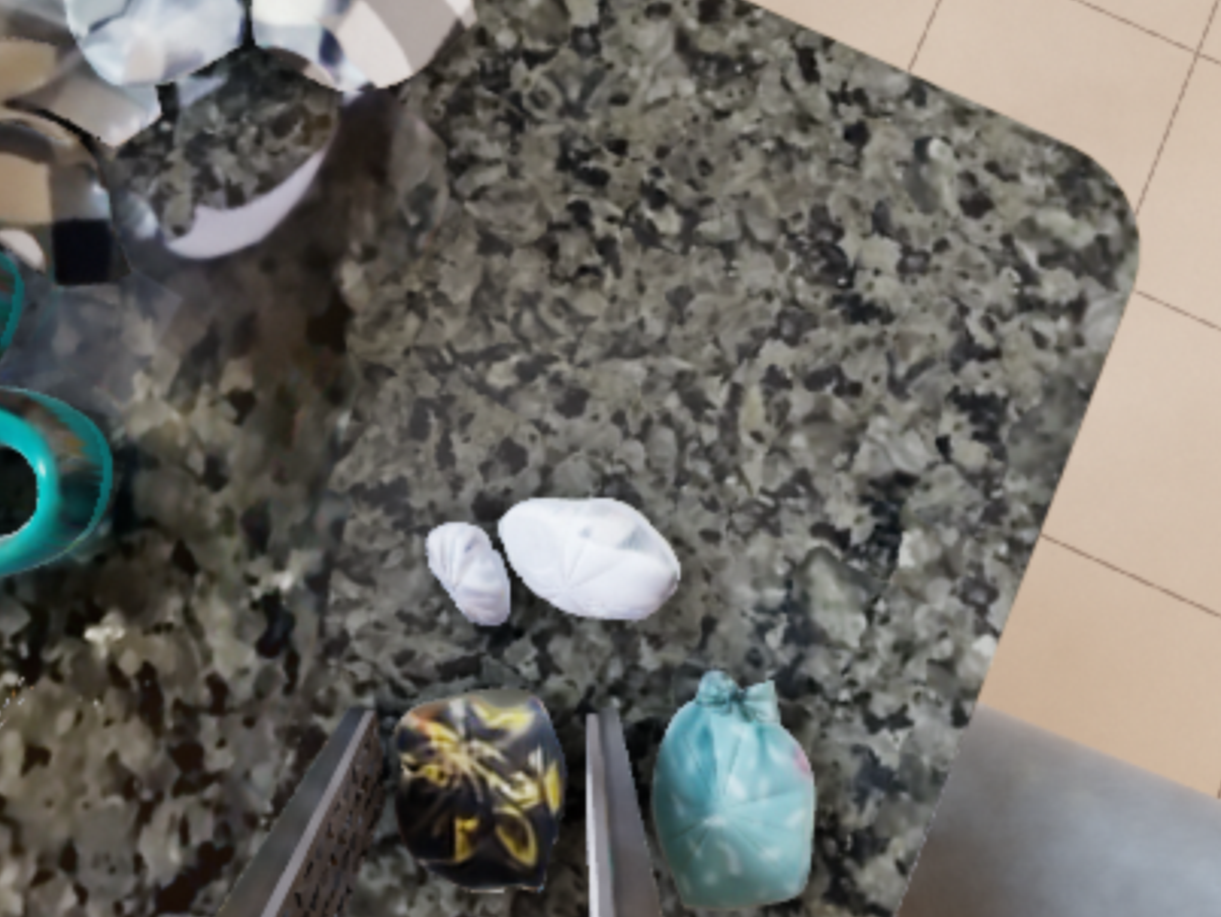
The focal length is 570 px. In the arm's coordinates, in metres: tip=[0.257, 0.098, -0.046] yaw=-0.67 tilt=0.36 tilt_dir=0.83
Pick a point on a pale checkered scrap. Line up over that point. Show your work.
Pale checkered scrap: at (183, 16)
Spot straight below the gripper: (489, 741)
Offset right in the image: about -0.075 m
Offset up in the image: about 0.173 m
Image right, in the arm's axes = (cos(yaw), sin(yaw)) = (cos(-0.67), sin(-0.67)) = (0.784, -0.621)
Image up, in the arm's axes = (-sin(yaw), cos(yaw)) = (0.621, 0.784)
Move = offset right * image right + offset up * image up = -0.075 * (0.784, -0.621) + 0.173 * (0.621, 0.784) = (0.049, 0.182) m
Goal = tip + move = (0.257, 0.098) + (0.049, 0.182) = (0.306, 0.280) m
Length of the move = sqrt(0.049^2 + 0.182^2) = 0.188 m
Lined up to begin with (within 0.02 m)? 0.188 >= 0.02, so no
